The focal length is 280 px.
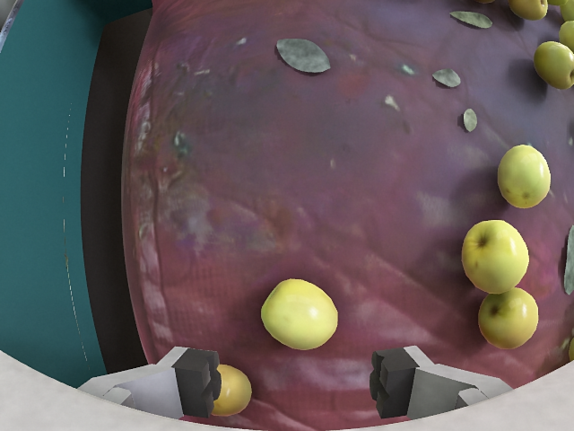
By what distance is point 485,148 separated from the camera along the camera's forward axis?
0.425ft

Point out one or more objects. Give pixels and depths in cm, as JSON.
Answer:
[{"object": "leaf", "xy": [462, 16], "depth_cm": 13.0}, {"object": "fruit", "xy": [293, 302], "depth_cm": 10.6}]

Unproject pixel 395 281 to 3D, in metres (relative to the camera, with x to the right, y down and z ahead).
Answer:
(0.056, 0.034, 0.132)

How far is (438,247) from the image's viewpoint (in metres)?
0.131

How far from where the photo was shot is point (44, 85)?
5.21 inches

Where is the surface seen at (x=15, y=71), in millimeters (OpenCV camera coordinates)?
(-182, -97, 101)

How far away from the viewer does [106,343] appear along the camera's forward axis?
0.660 feet

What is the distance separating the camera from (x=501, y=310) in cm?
10.0

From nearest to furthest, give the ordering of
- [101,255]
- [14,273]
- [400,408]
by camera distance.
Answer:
[400,408] → [14,273] → [101,255]

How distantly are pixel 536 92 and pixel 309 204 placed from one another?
185mm

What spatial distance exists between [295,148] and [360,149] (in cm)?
3.4

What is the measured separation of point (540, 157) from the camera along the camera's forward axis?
9.5 cm

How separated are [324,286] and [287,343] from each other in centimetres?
3.7

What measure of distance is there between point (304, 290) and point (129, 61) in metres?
0.346

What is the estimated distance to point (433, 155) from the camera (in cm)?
13.3

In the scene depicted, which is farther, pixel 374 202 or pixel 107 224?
pixel 107 224

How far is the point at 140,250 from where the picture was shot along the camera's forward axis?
0.147 metres
